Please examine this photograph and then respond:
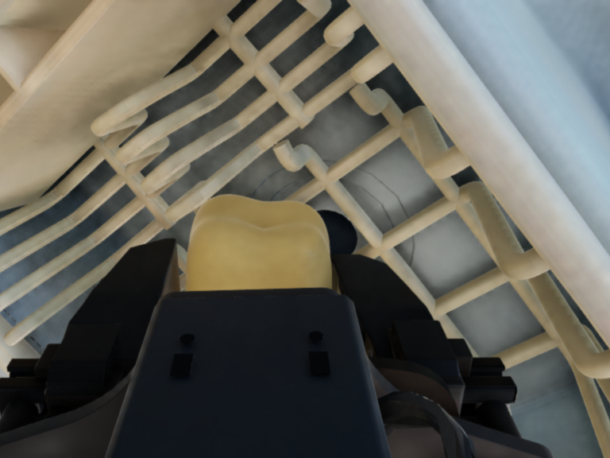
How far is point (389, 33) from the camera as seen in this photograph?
0.099m

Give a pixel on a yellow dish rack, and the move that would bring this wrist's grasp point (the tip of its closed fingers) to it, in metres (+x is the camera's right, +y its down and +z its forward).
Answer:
(72, 69), offset (-0.033, -0.046, -0.039)

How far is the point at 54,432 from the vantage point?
0.094 metres

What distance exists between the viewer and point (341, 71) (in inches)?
6.38

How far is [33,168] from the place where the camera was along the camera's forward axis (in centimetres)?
15.3

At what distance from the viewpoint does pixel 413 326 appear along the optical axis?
120mm

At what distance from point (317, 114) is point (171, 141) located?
0.044 metres

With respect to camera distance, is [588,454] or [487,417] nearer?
[487,417]

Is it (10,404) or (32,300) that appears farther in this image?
(32,300)

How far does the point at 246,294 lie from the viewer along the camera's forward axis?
0.286 feet

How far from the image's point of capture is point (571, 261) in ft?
0.359

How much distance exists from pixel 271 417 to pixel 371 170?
4.62 inches

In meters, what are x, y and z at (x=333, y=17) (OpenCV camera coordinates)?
(0.007, -0.053, 0.157)

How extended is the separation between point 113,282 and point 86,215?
4.9 cm

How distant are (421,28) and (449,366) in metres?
0.057

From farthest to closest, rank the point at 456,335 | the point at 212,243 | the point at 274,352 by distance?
1. the point at 456,335
2. the point at 212,243
3. the point at 274,352

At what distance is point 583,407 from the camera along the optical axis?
7.09 inches

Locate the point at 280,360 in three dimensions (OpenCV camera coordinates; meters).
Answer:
(-0.003, 0.015, 0.072)
